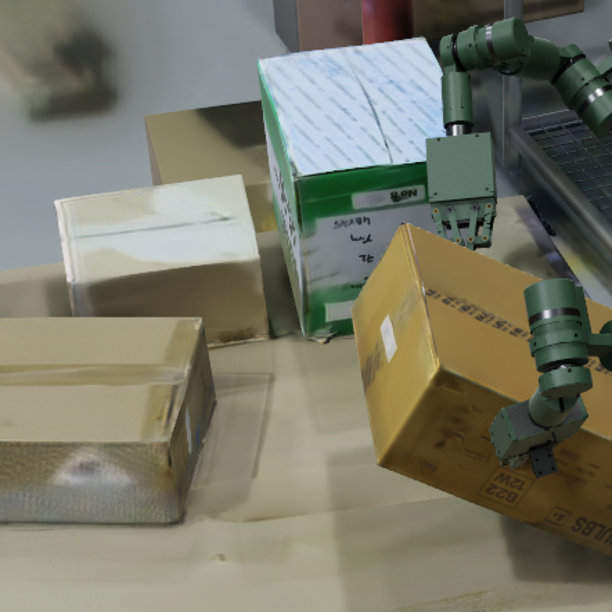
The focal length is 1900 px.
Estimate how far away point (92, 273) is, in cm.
287.5
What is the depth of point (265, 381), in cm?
291.3
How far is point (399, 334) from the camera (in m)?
2.41
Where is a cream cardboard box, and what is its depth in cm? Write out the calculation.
Pixel: (133, 245)
Opposite edges: (66, 281), (259, 254)
Apparent span = √((259 - 66)² + (281 - 254)²) = 195 px
Actual span ≈ 29.3 cm
Distance = focal length × actual span / apparent span = 1900 × 29.3 / 195 = 285.5 cm
